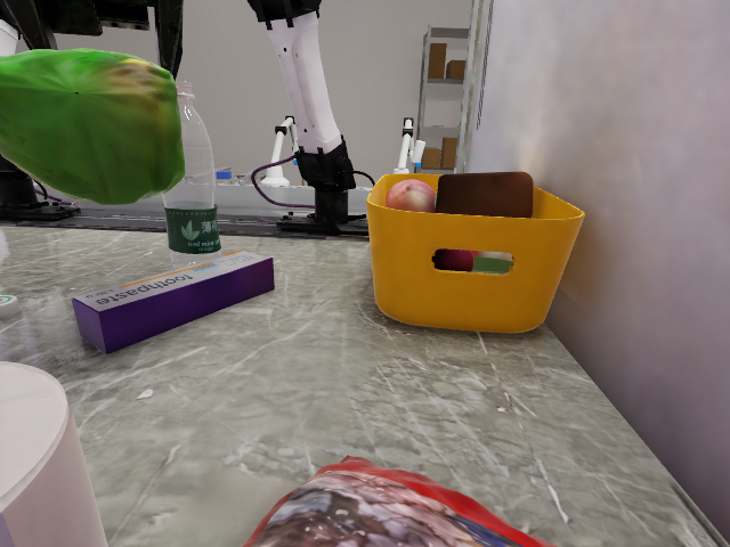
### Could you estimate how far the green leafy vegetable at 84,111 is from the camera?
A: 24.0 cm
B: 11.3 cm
A

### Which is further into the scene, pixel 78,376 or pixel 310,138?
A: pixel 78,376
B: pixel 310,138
B

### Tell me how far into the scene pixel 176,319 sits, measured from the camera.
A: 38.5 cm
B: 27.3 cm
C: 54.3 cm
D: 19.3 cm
A

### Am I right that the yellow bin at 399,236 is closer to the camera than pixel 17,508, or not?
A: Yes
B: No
B

